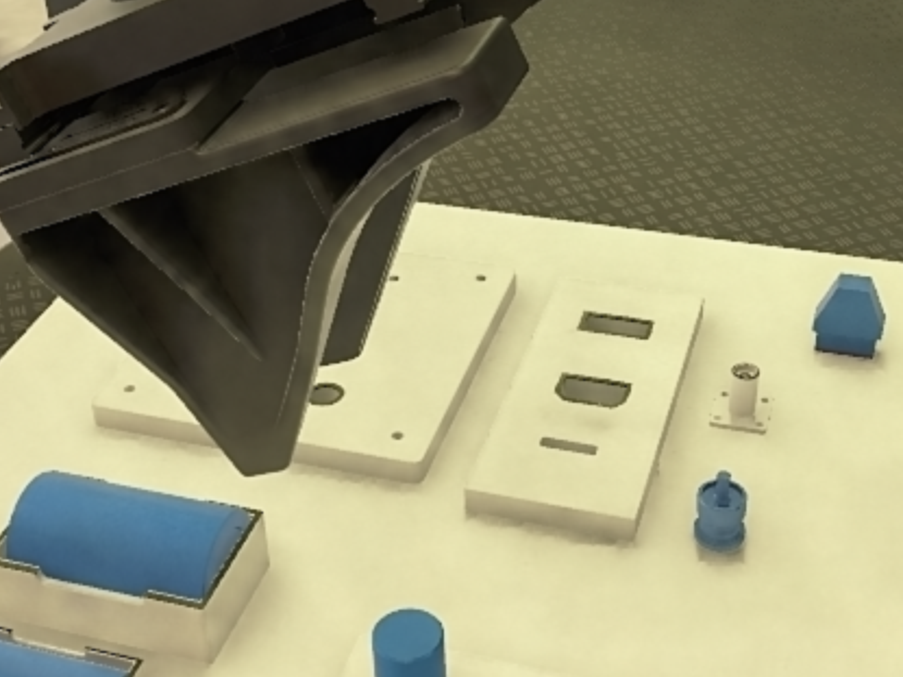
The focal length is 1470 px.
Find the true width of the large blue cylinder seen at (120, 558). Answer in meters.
approximately 0.028 meters
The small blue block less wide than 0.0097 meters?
nope
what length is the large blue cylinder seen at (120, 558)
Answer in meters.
approximately 0.059 meters
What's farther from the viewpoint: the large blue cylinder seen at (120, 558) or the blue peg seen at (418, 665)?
the large blue cylinder
